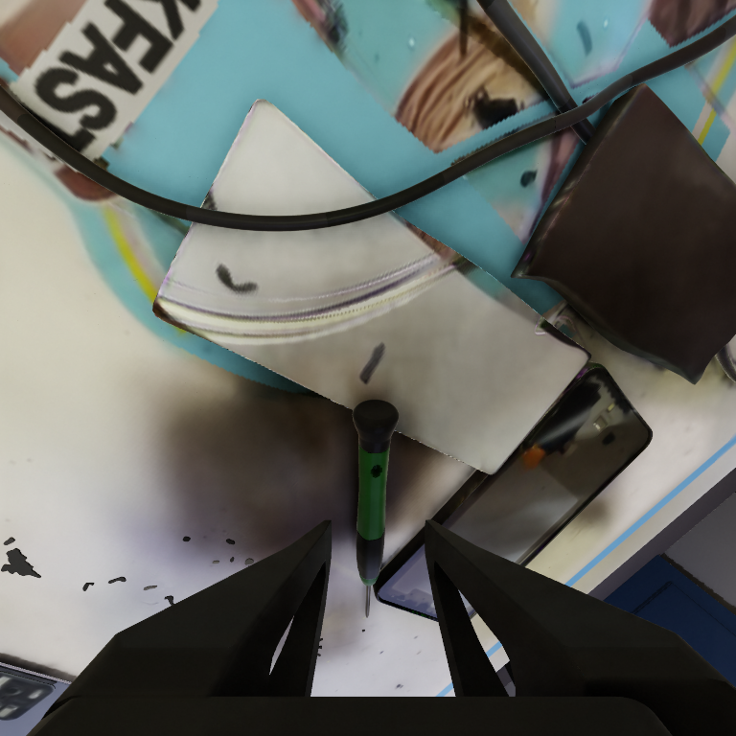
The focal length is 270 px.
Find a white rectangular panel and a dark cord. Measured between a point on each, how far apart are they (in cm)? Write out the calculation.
White rectangular panel: at (393, 280), depth ≈ 9.5 cm
Dark cord: at (7, 102), depth ≈ 6.3 cm
Gap in the image plane ≈ 9.9 cm
Depth gap = 9.5 - 6.3 = 3.2 cm
Distance = √(gap in the image plane² + depth gap²) = √(9.9² + 3.2²) = 10.4 cm
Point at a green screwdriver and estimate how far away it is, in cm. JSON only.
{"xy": [374, 439], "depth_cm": 9.5}
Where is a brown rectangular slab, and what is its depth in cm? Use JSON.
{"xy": [637, 255], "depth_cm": 10.6}
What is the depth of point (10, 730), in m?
0.125
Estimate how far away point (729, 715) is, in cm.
3.2
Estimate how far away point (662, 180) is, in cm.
9.7
